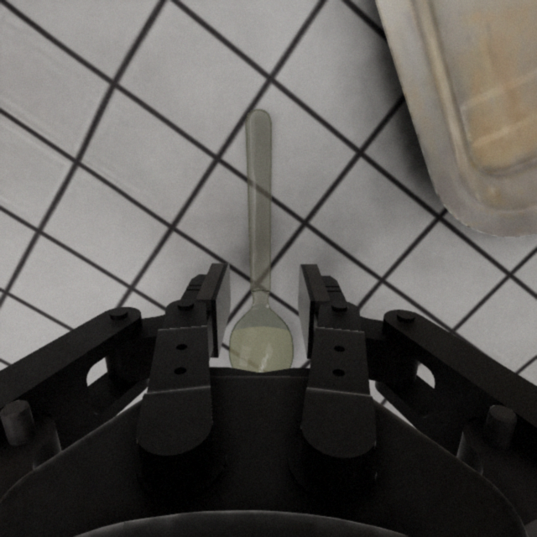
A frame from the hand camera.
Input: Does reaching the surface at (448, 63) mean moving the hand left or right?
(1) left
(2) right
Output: (2) right
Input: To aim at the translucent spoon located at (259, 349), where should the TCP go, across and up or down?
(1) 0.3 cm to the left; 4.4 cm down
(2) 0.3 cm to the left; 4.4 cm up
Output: (1) 0.3 cm to the left; 4.4 cm down
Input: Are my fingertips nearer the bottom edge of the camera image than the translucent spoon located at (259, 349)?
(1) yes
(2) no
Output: (2) no
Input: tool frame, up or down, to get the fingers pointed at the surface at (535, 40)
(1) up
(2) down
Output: (1) up
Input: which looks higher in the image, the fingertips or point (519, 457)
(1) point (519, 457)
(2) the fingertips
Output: (2) the fingertips
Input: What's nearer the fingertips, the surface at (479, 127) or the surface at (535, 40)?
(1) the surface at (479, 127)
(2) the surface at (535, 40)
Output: (1) the surface at (479, 127)
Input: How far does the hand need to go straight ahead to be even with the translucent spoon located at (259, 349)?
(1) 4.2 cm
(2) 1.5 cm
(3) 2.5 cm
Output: (3) 2.5 cm
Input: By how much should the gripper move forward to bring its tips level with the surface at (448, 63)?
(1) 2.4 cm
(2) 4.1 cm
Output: (1) 2.4 cm
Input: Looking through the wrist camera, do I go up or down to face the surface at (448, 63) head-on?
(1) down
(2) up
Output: (2) up
